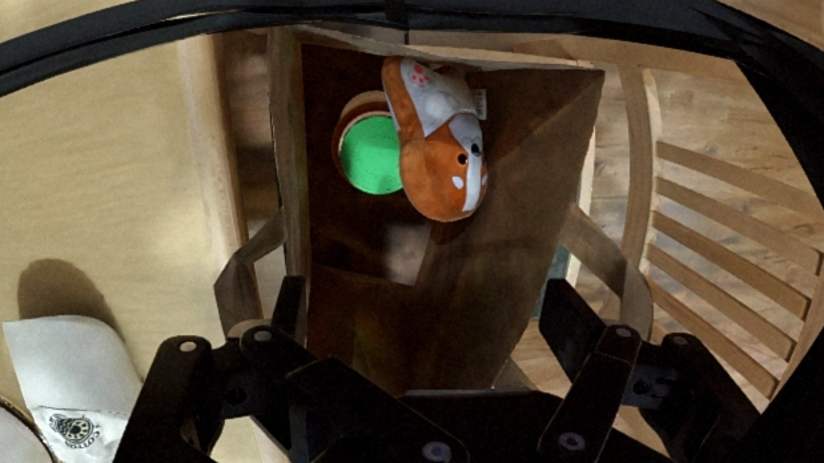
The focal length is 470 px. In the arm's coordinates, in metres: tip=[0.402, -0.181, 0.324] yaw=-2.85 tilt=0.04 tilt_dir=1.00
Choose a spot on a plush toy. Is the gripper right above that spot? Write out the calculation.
Plush toy: pixel (429, 96)
Going straight down, the gripper lands at: (390, 156)
Offset right in the image ≈ 0.025 m
Offset up in the image ≈ 0.057 m
Image right, in the arm's axes = (cos(yaw), sin(yaw)) = (cos(-2.85), sin(-2.85)) = (-0.958, -0.287)
Image up, in the arm's axes = (-sin(yaw), cos(yaw)) = (0.287, -0.958)
Move = offset right × image right + offset up × image up = 0.025 × (-0.958, -0.287) + 0.057 × (0.287, -0.958) = (-0.008, -0.062) m
Goal = tip + move = (0.402, -0.181) + (-0.008, -0.062) = (0.394, -0.243) m
Length of the move = √((-0.008)² + (-0.062)²) = 0.063 m
Lined up (within 0.02 m)? 0.063 ≥ 0.02, so no
